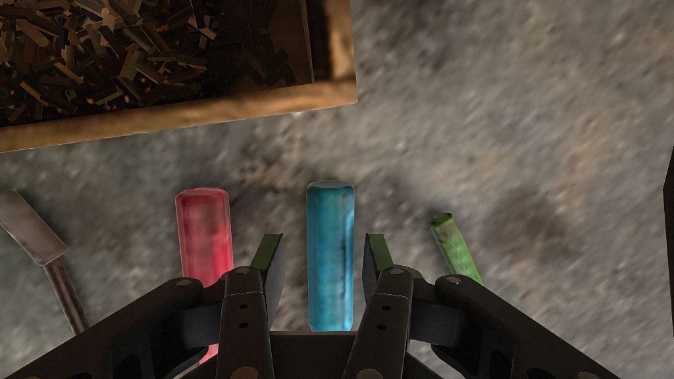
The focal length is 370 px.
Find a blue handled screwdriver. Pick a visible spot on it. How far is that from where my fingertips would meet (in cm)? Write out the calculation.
Where the fingertips would meet: at (324, 255), depth ~ 17.6 cm
Blue handled screwdriver: at (331, 214), depth ~ 16.5 cm
Forward = object depth - fingertip depth = 16.5 - 17.6 = -1.1 cm
Right of the fingertips ~ 0.4 cm
Down from the fingertips ~ -2.1 cm
Distance = sqrt(forward**2 + right**2 + down**2) = sqrt((-1.1)**2 + 0.4**2 + (-2.1)**2) = 2.4 cm
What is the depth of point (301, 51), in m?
0.160
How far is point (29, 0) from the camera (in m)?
0.142
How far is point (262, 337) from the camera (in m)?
0.087
